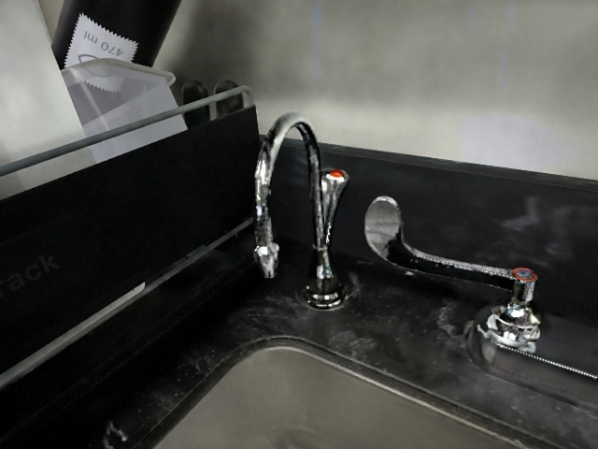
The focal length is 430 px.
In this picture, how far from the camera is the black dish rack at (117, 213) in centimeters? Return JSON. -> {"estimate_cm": 24.7}
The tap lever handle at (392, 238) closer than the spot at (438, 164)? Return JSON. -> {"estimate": true}
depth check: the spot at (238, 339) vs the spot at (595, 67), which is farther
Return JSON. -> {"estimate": "spot at (238, 339)"}
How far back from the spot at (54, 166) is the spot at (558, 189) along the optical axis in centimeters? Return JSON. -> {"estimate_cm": 5.9}
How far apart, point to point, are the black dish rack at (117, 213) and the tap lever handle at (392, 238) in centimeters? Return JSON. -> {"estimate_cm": 16.9}
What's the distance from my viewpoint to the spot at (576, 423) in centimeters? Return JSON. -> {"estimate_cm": 24.9}
